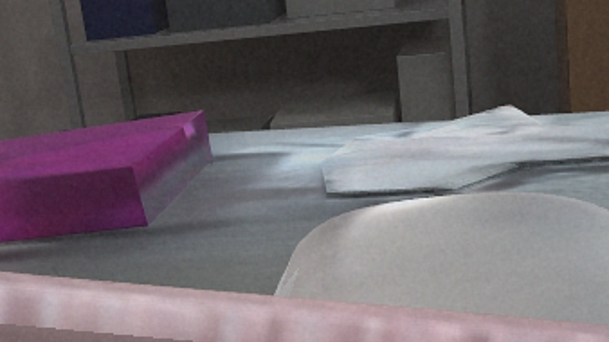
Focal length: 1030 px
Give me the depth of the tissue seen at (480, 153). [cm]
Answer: 35.6
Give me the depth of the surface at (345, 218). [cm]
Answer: 23.3
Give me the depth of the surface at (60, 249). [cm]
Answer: 31.3
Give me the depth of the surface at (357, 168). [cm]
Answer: 35.6
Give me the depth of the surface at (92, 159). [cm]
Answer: 33.5
